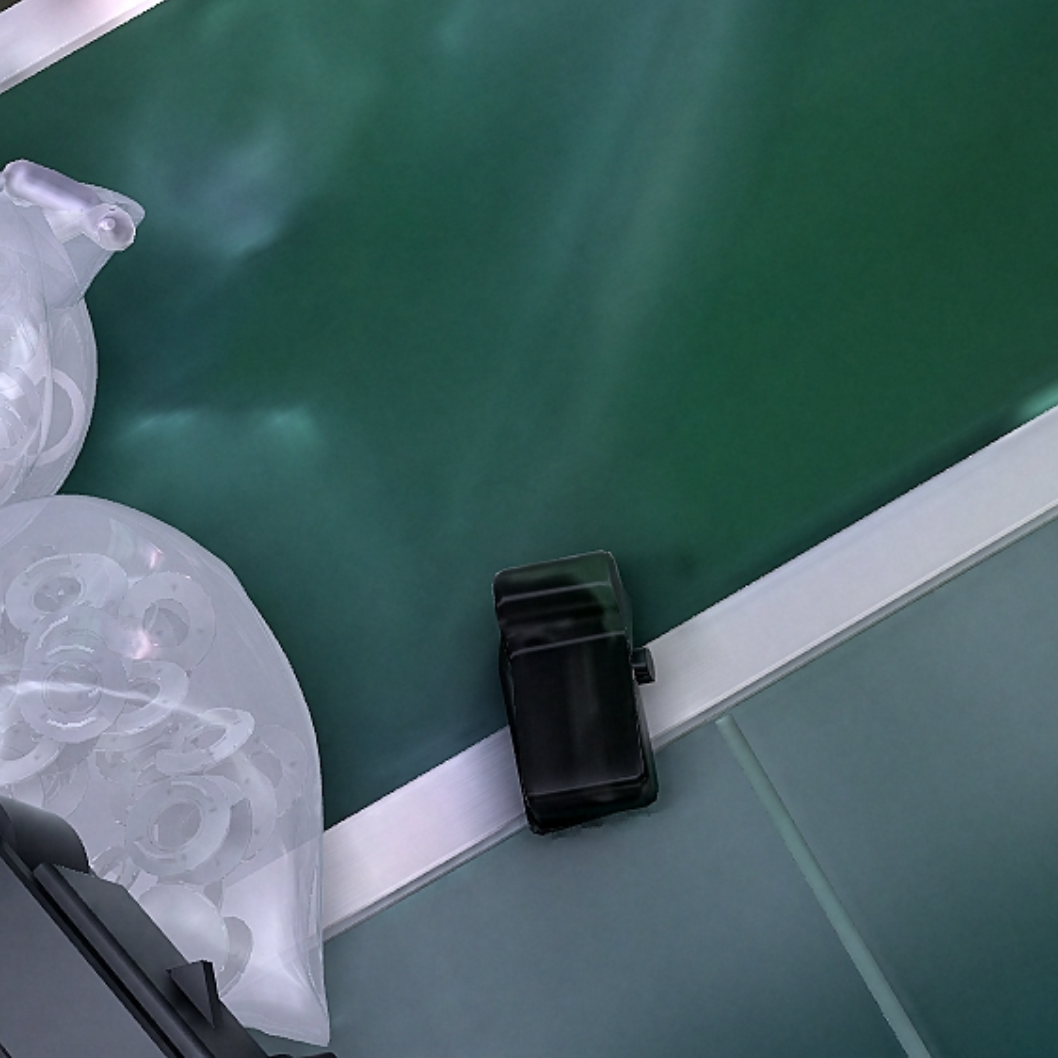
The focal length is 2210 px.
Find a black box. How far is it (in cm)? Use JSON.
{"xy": [599, 735], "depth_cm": 92.4}
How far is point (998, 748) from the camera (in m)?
0.927
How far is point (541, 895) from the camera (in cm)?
93.9
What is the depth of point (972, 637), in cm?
94.2
